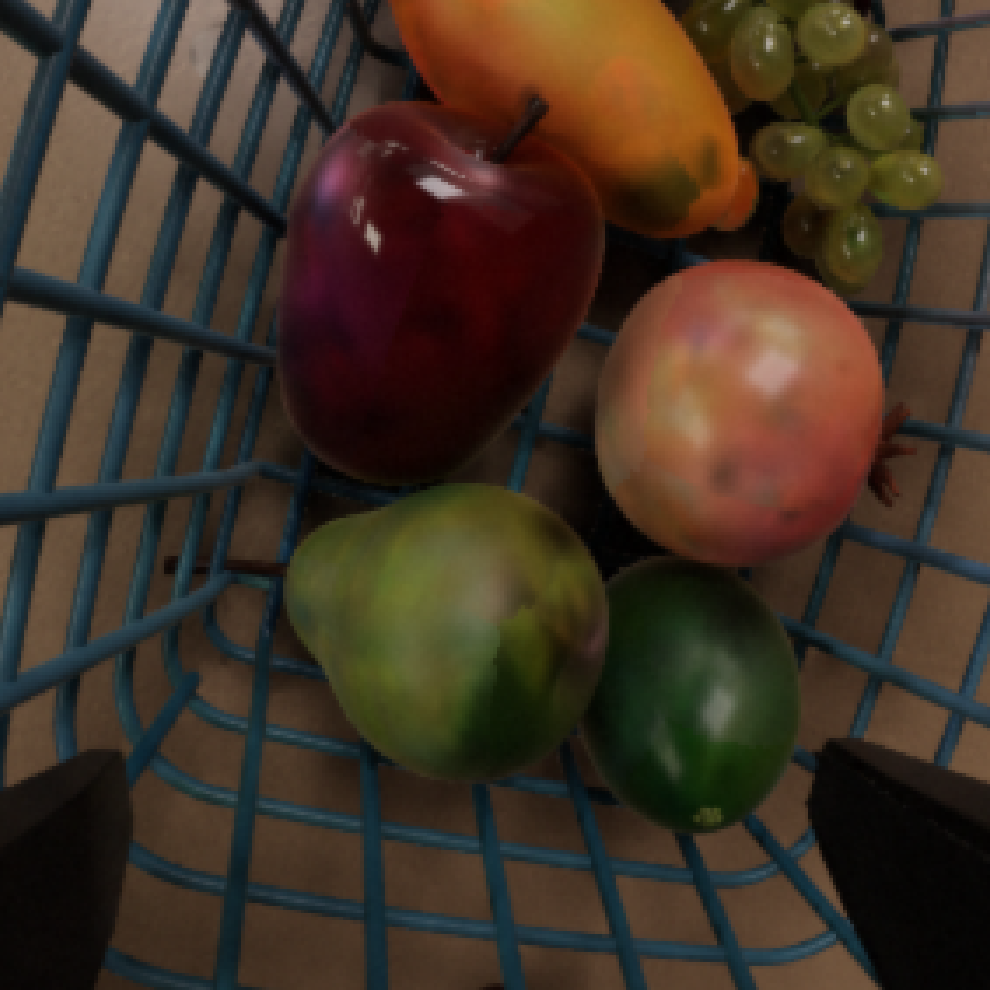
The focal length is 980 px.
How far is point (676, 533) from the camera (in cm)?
22.1
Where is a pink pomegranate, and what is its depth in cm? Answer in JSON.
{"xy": [690, 453], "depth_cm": 20.5}
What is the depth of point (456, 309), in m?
0.18
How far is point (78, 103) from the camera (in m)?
0.24
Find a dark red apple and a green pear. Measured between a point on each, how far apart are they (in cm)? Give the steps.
Dark red apple: pixel (484, 239), depth ≈ 17.8 cm
Green pear: pixel (449, 638), depth ≈ 19.7 cm
Gap across the image ≈ 7.7 cm
Depth gap = 19.7 − 17.8 = 1.9 cm
Total distance = √(gap across the image² + depth gap²) = √(7.7² + 1.9²) = 7.9 cm
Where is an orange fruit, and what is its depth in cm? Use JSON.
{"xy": [652, 166], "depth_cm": 20.6}
